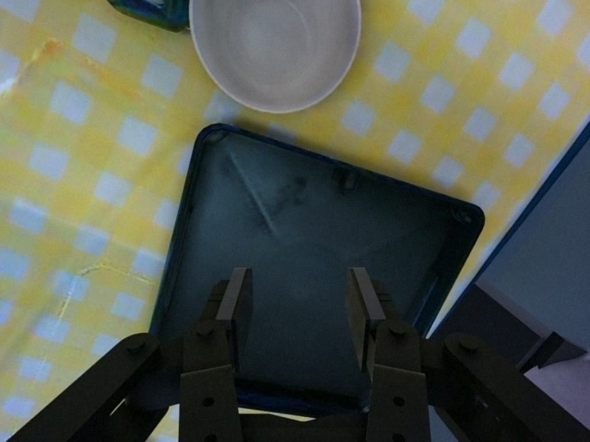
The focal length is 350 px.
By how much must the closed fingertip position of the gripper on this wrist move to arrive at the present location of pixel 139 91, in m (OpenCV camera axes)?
(-0.132, -0.138, 0.147)

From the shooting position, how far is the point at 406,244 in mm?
373

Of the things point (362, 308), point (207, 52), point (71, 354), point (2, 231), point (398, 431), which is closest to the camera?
point (398, 431)

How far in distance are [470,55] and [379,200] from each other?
0.506 ft

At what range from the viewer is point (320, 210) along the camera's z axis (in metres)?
0.347

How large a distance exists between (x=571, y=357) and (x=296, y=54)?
0.499m

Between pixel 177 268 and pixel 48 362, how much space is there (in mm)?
182

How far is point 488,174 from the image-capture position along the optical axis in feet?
1.191

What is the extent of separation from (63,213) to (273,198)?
0.190m

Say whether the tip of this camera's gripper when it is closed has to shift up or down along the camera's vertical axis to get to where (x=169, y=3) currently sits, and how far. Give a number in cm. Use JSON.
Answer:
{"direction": "up", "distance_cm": 18.4}

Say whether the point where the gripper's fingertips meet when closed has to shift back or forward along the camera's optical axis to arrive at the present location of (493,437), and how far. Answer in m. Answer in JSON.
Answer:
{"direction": "back", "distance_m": 0.051}

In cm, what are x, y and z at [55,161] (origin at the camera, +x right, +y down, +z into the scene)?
(-20.6, -5.1, 30.1)

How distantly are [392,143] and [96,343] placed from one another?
14.34 inches

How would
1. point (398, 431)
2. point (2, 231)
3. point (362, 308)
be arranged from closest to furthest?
point (398, 431), point (362, 308), point (2, 231)

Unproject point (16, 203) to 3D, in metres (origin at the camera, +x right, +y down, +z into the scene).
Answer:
(-0.244, -0.015, 0.308)

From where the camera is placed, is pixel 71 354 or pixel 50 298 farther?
pixel 71 354

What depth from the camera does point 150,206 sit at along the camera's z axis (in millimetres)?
325

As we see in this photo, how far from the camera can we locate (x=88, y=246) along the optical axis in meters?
0.329

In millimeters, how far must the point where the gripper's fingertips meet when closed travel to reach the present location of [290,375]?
305

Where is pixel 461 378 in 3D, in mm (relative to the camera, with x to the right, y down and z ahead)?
(46, 43, 96)

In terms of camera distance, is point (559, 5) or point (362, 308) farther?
point (559, 5)

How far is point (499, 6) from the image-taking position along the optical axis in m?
0.309

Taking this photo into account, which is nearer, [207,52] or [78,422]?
[78,422]

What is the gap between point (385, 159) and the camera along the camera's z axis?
342 millimetres

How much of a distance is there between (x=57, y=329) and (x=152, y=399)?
12.92 inches

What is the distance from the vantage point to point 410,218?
1.192 ft

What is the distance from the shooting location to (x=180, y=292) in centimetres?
35.4
